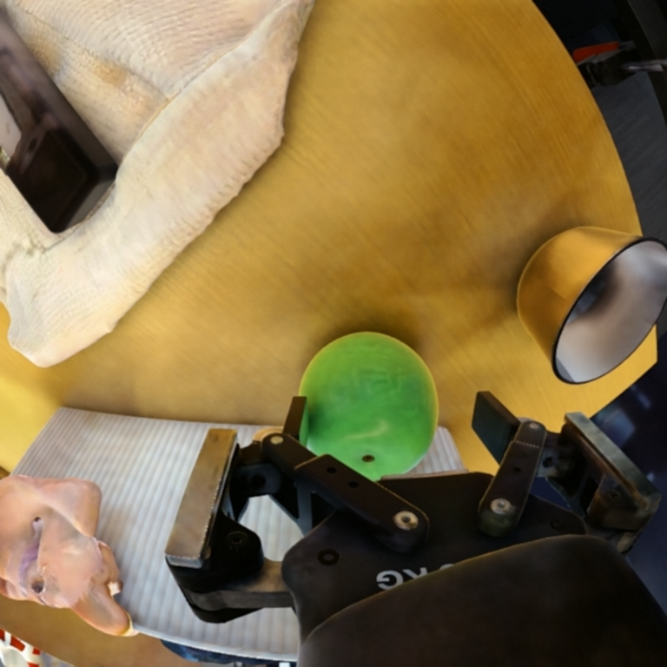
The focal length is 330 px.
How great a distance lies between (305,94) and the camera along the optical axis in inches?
4.82

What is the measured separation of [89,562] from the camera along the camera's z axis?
0.111m

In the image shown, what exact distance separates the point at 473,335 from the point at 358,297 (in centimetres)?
8.0

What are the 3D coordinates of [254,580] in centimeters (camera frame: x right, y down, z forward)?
(-1.9, 5.9, 6.2)

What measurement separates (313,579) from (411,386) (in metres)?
0.104

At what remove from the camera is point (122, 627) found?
3.38 inches

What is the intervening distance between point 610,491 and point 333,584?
85mm

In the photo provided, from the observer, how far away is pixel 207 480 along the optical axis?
0.082 metres

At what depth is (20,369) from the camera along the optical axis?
21.0 cm

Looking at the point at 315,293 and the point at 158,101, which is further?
the point at 315,293

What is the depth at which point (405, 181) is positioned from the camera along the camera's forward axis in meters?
0.146

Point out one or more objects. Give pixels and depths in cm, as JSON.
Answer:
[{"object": "metal cup", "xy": [589, 333], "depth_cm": 16.0}]

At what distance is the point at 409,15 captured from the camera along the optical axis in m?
0.099

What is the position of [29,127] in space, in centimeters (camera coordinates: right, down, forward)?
(-14.0, -9.5, 8.2)

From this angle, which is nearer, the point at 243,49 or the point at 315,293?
the point at 243,49

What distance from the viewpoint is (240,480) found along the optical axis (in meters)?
0.105

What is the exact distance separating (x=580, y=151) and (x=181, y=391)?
0.304 m

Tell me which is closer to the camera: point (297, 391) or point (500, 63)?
point (500, 63)
